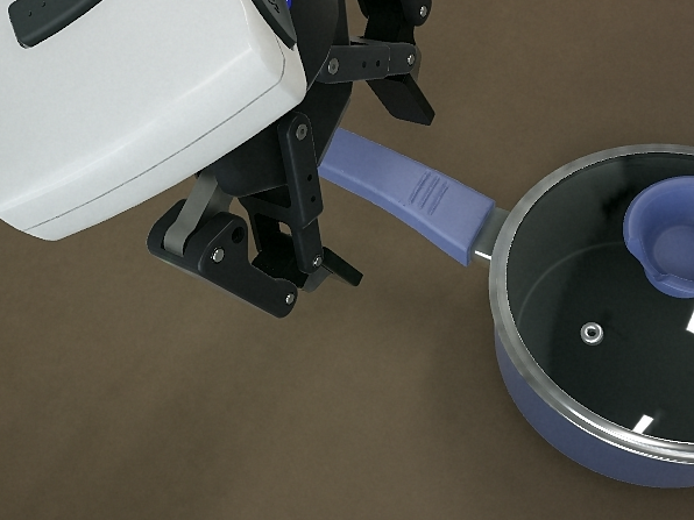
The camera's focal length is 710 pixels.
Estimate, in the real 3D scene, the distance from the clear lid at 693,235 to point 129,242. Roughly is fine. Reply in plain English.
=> ~0.37 metres
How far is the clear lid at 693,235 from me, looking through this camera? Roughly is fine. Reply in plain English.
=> 0.33 metres.
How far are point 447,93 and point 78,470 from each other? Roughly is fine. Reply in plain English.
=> It comes to 0.37 metres.
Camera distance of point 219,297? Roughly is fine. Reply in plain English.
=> It's roughly 0.48 metres from the lens.
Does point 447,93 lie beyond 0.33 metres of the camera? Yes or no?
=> Yes.
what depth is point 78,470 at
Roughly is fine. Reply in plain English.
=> Estimated at 0.43 metres.
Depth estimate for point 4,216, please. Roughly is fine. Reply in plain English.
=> Somewhere near 0.13 metres.
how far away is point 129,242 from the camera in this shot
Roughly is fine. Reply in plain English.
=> Roughly 0.51 metres from the viewpoint.
